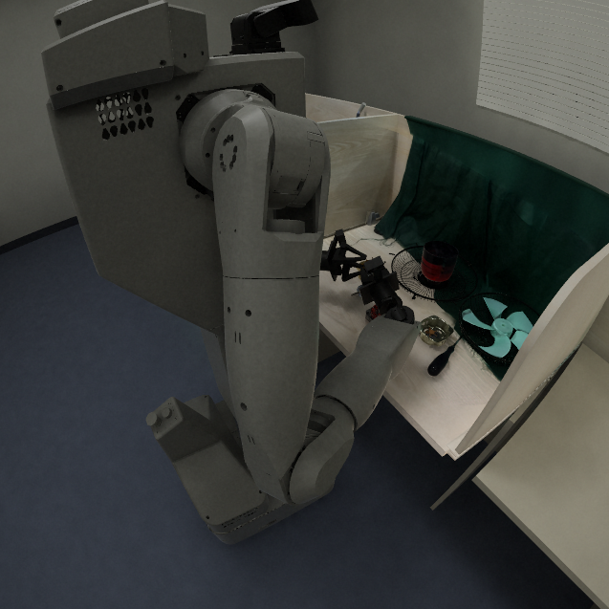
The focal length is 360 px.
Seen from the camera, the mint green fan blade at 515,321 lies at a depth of 94.5 cm.
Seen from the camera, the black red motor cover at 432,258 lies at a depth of 103.7 cm.
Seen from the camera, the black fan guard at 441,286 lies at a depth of 112.0 cm.
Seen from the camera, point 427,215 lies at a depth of 128.1 cm.
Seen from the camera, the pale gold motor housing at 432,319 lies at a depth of 96.9 cm.
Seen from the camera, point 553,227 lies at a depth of 83.0 cm.
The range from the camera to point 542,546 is 50.7 cm.
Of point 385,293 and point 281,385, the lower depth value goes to point 281,385.
